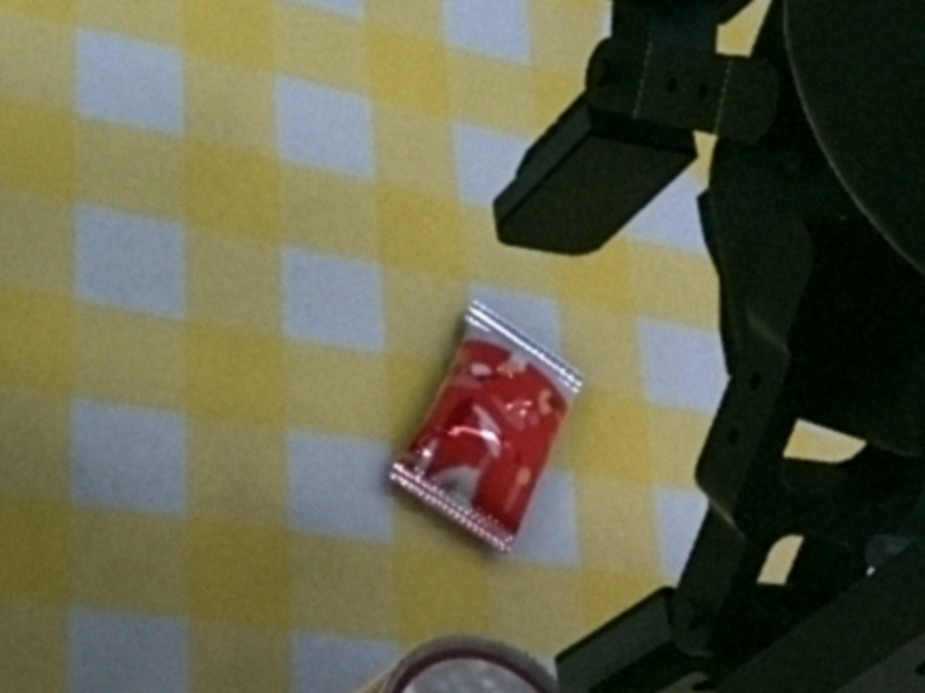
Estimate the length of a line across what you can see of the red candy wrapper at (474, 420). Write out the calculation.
True span ~ 3.3 cm
Endpoints: (434, 401), (547, 455)
Apparent span = sqrt((547 - 434)**2 + (455 - 401)**2) = 125 px
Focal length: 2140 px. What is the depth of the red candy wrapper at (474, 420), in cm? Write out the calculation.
Depth = focal length * true span / apparent span = 2140 * 3.3 / 125 = 56.5 cm
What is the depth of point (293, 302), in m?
0.560
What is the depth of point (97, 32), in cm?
56.2
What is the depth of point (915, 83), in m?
0.253
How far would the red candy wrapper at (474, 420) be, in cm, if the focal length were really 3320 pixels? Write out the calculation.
Depth = focal length * true span / apparent span = 3320 * 3.3 / 125 = 87.6 cm
